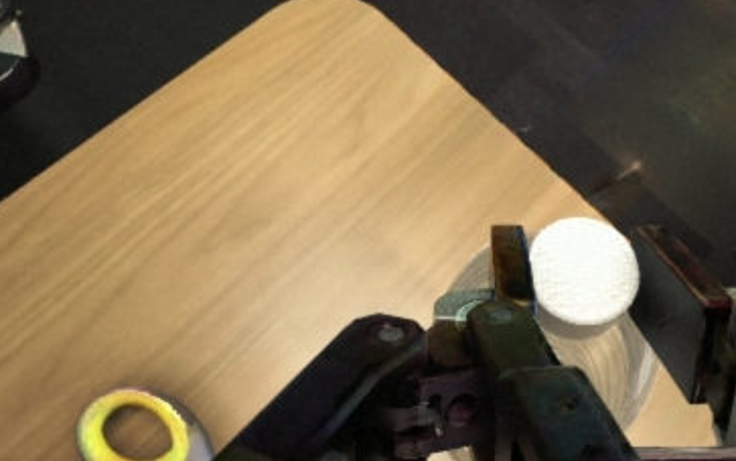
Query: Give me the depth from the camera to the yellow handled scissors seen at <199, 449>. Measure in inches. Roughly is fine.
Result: 14 inches
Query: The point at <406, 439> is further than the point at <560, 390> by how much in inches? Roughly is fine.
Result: 1 inch
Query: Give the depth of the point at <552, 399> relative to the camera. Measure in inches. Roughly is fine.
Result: 4 inches
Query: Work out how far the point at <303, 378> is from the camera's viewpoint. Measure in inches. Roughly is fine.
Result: 4 inches
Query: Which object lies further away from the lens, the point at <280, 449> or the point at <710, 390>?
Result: the point at <710, 390>
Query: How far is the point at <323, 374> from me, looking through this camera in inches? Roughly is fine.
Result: 4 inches
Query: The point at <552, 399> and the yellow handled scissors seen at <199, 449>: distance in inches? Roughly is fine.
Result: 12 inches
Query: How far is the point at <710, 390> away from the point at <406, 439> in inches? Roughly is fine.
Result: 2 inches
